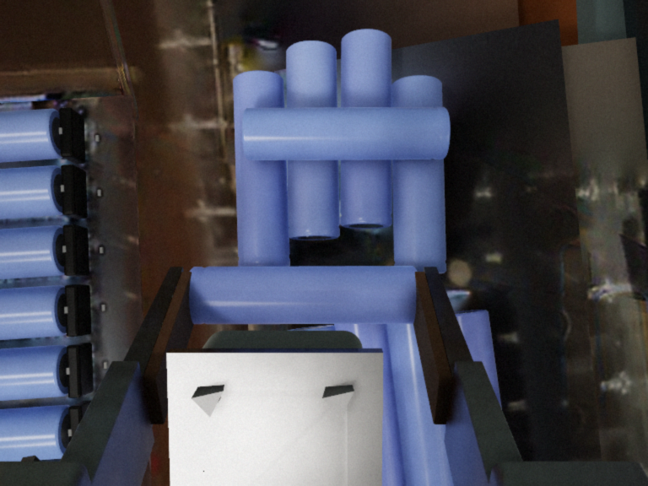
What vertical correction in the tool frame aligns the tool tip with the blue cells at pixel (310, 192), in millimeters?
up: 13

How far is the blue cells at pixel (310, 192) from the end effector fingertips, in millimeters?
43

